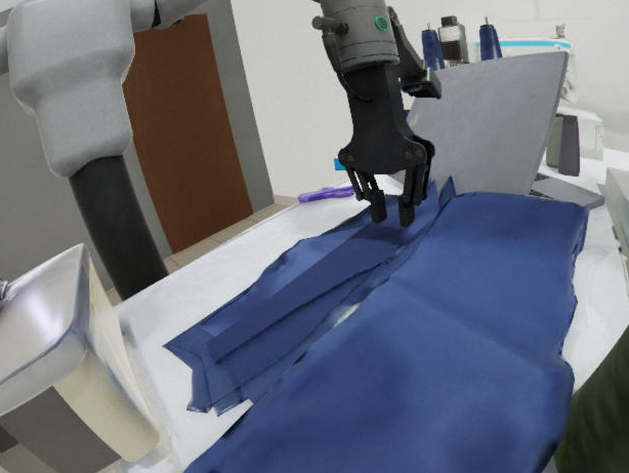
What distance is the purple thread snips at [329, 194] from the camera at? I need it in mm.
489 mm.
What's the spatial distance between point [476, 436] and the purple thread snips at [329, 194]? I need it in mm.
437 mm.
Let me know the depth of point [268, 419]. I need it in mm.
119 mm.
Quick one: depth of point [370, 102]? I need it in mm.
218 mm.
distance camera point [221, 317]
I need it in mm.
238 mm.
